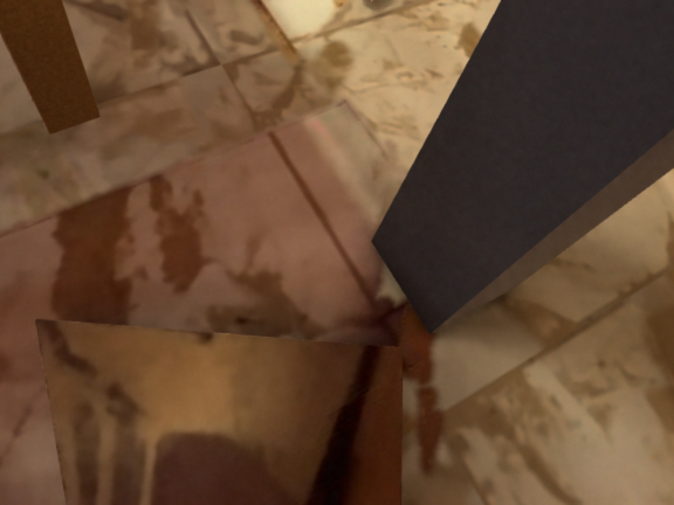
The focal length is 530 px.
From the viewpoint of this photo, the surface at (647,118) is 24.7 cm away.
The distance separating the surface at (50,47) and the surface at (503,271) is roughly 42.4 cm.
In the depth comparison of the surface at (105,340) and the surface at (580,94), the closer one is the surface at (580,94).
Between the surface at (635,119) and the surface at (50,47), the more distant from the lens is the surface at (50,47).
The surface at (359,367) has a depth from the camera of 43.1 cm.
